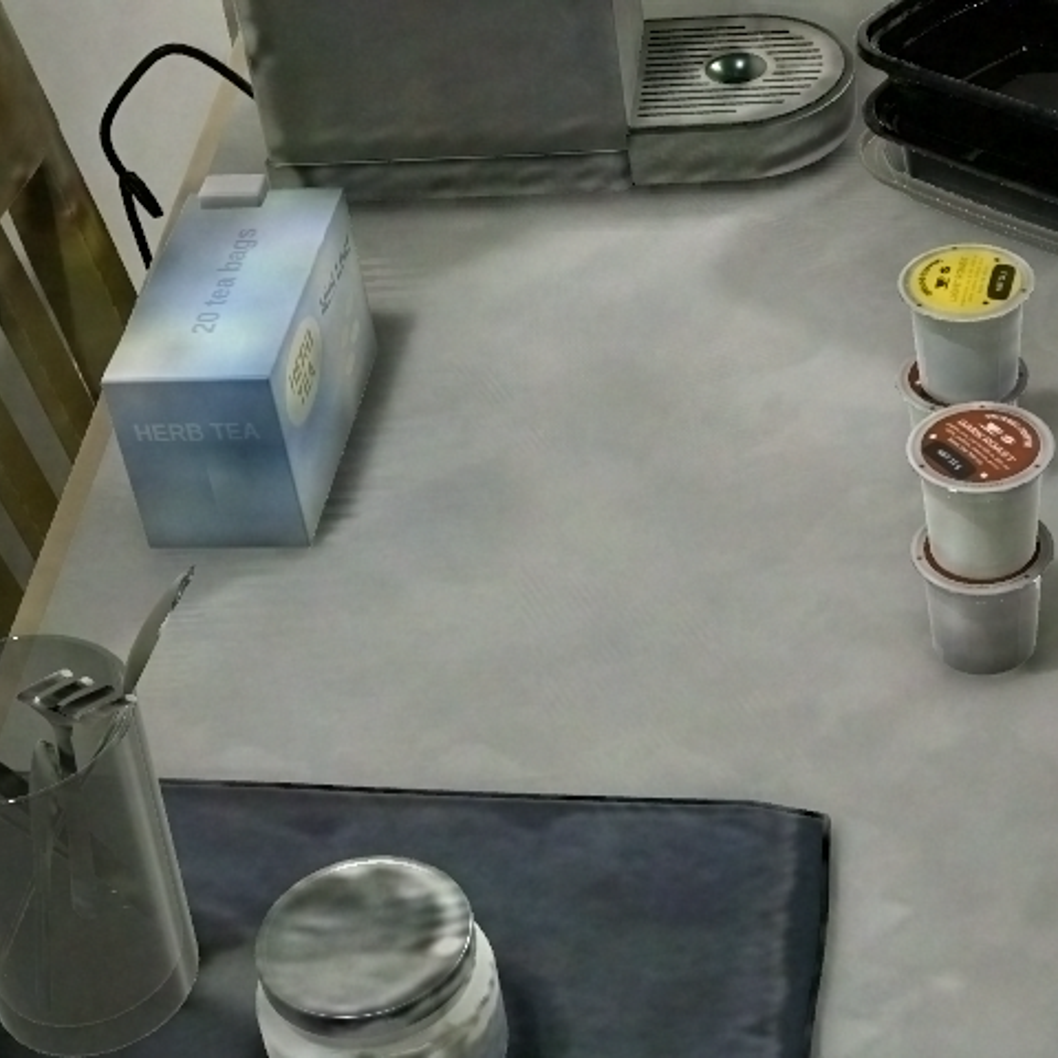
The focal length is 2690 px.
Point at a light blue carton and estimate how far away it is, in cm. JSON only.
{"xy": [245, 316], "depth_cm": 102.9}
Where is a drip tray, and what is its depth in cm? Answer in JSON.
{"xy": [743, 115], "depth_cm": 120.9}
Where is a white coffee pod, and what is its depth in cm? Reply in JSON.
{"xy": [975, 468], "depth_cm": 90.6}
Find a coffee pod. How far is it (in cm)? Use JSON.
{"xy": [946, 327], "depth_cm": 98.3}
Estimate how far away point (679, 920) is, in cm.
87.4
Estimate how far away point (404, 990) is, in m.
0.786
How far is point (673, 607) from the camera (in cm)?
100.3
